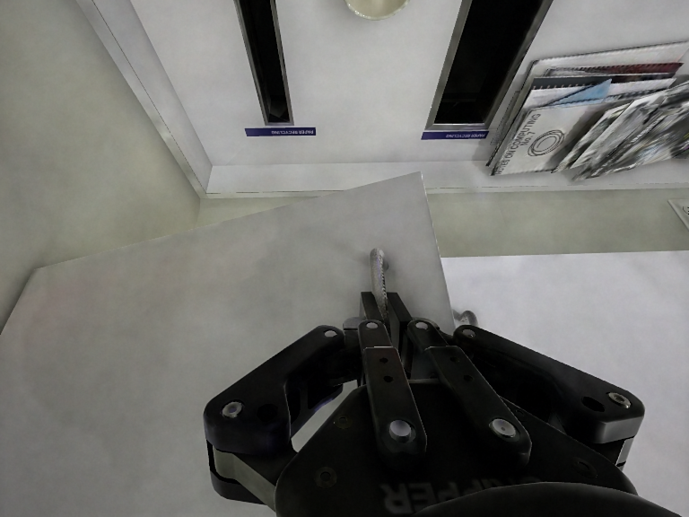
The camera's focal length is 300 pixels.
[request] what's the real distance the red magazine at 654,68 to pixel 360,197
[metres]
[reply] 0.838 meters
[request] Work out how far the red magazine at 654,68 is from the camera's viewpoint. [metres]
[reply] 0.634 meters
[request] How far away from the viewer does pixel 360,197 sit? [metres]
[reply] 0.237 meters
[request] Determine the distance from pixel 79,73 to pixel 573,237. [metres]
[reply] 1.057 meters
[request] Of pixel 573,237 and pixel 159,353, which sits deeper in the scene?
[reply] Pixel 573,237
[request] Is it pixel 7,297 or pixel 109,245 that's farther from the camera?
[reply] Pixel 109,245
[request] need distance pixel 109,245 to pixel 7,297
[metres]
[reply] 0.162 meters
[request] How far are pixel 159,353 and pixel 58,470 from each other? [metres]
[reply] 0.100 meters
